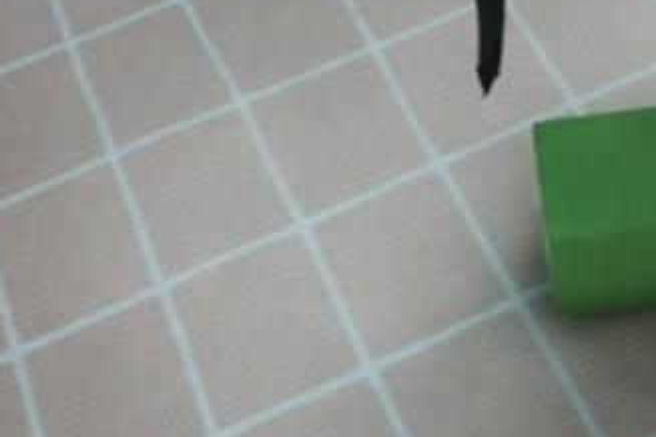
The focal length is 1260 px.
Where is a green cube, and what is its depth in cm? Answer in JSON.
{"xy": [626, 173], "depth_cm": 27.8}
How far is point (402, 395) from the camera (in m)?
0.290
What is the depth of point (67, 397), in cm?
30.1
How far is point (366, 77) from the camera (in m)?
0.348
